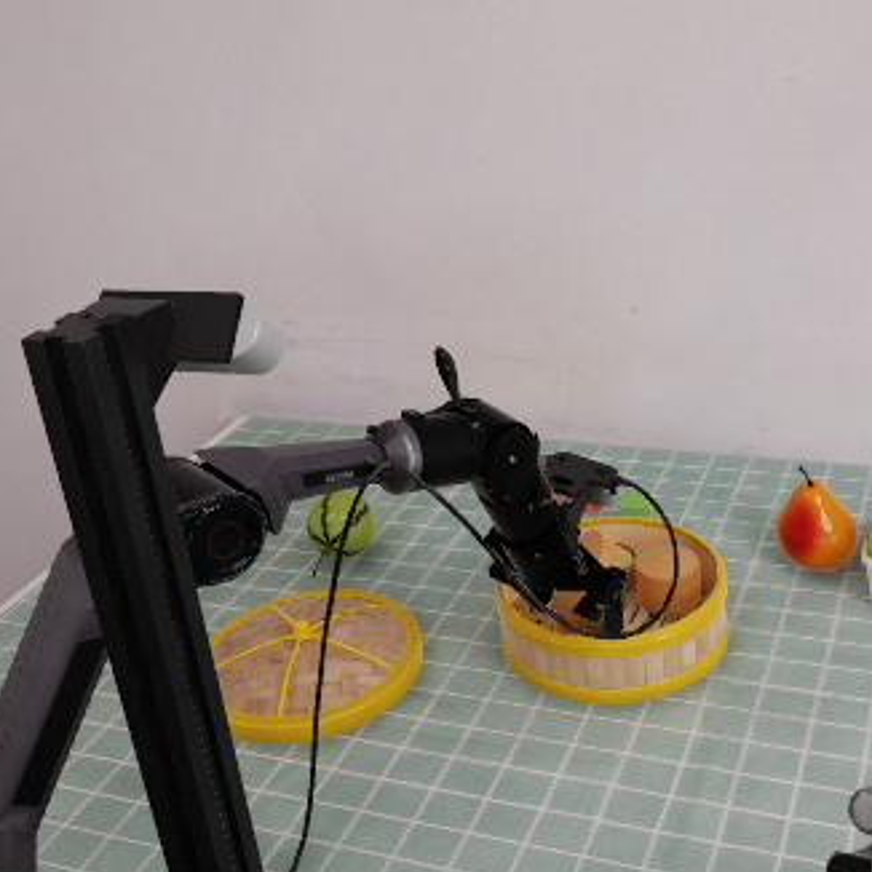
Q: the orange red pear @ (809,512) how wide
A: Something like 0.08 m.
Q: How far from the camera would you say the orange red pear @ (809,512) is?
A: Roughly 1.23 m from the viewpoint.
